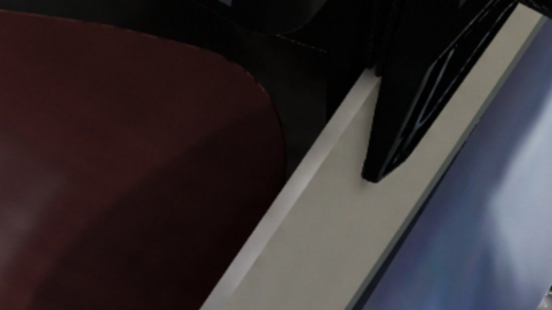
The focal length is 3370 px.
1. Checking: how far is the surface at (233, 44) from my camera right now?
62.6 centimeters, roughly.
2. From where this photo was taken, how far away is the surface at (10, 76)?
That's 57.9 centimeters.
3. Please give distance of the surface at (62, 293) from the surface at (207, 136).
~3.7 centimeters
4. Please tell me the depth of the surface at (74, 253) as seen from the camera.
Looks like 58.2 centimeters.
5. Check: the surface at (207, 136) nearer than 100 centimeters to camera? (Y/N)
Y
6. I'd like the distance from the camera to the surface at (286, 104).
Roughly 62.0 centimeters from the viewpoint.
7. Length of the straight line joining the surface at (251, 250) and the surface at (286, 104)?
8.5 centimeters
8. What distance is the surface at (62, 293) from the camera at?
Estimated at 57.9 centimeters.
